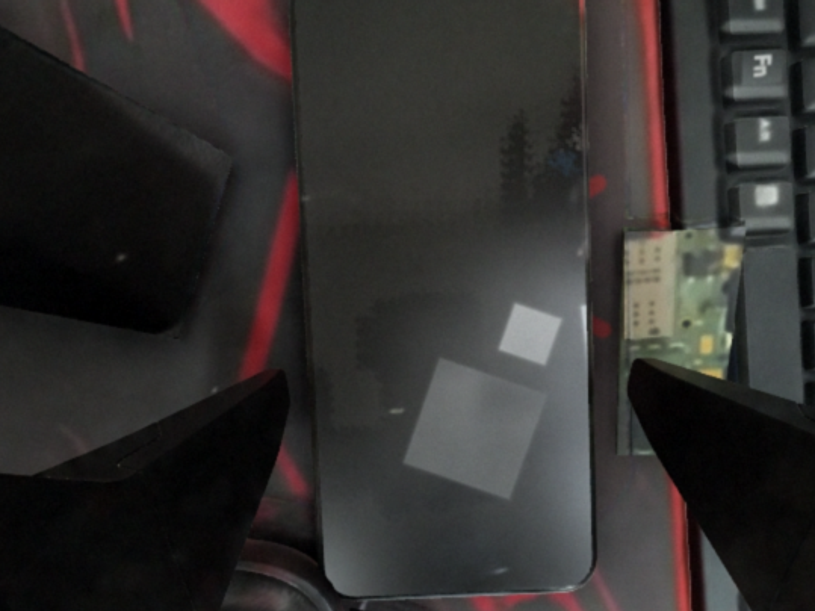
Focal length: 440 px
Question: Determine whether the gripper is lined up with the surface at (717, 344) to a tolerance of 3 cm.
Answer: no

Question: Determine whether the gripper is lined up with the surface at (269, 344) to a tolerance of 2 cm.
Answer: no

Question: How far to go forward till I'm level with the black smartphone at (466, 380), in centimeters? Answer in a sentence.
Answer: The forward offset of the black smartphone at (466, 380) from the gripper's fingertips along the tool axis is 0.5 cm.

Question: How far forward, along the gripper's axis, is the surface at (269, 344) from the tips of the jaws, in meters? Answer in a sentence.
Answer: Along the gripper's pointing direction, the surface at (269, 344) lies ahead of the fingertips by 0.017 m.

